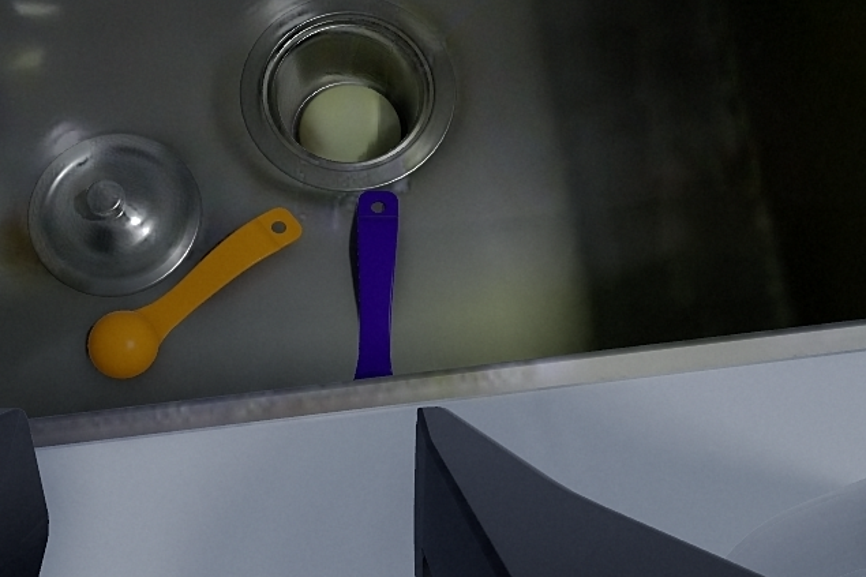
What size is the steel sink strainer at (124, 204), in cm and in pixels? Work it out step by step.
Physical size ≈ 7.8 cm
Endpoints: (53, 276), (175, 154)
Size in the image = sqrt((175 - 53)^2 + (276 - 154)^2) = 173 px
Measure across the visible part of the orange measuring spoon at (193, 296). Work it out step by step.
Physical size ≈ 10.8 cm
Endpoints: (94, 363), (299, 226)
Size in the image = sqrt((299 - 94)^2 + (363 - 226)^2) = 247 px
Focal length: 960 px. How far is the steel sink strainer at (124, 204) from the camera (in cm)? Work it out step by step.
Distance from the camera = focal length * physical size / size in the image = 960 * 7.8 / 173 = 43.3 cm
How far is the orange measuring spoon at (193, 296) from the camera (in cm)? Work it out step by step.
Distance from the camera = focal length * physical size / size in the image = 960 * 10.8 / 247 = 42.0 cm
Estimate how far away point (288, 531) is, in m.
0.19
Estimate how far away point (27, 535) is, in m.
0.09
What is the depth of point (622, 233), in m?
0.43
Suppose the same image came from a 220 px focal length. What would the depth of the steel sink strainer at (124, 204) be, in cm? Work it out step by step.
Distance from the camera = focal length * physical size / size in the image = 220 * 7.8 / 173 = 9.9 cm
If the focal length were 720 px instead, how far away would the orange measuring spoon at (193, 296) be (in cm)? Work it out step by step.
Distance from the camera = focal length * physical size / size in the image = 720 * 10.8 / 247 = 31.5 cm
